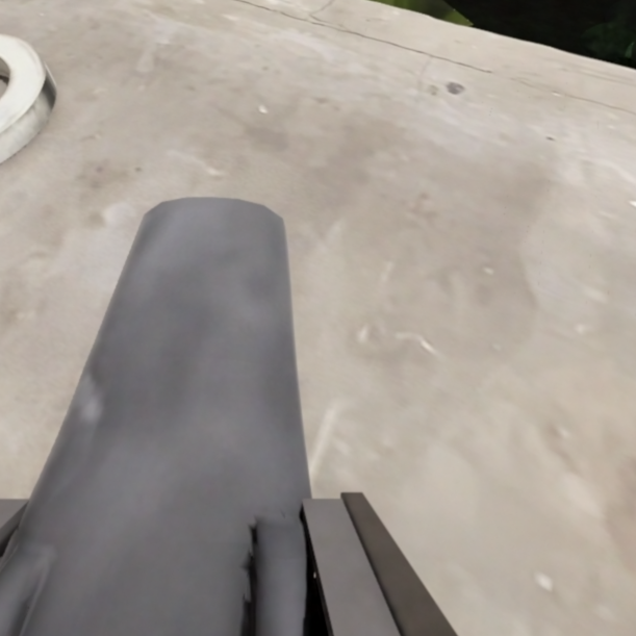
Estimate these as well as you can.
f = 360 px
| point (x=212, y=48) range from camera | 0.179 m |
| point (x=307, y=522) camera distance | 0.071 m |
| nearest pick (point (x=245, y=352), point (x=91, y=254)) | Point (x=245, y=352) |
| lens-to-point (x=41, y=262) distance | 0.122 m |
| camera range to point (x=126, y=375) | 0.074 m |
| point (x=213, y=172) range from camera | 0.150 m |
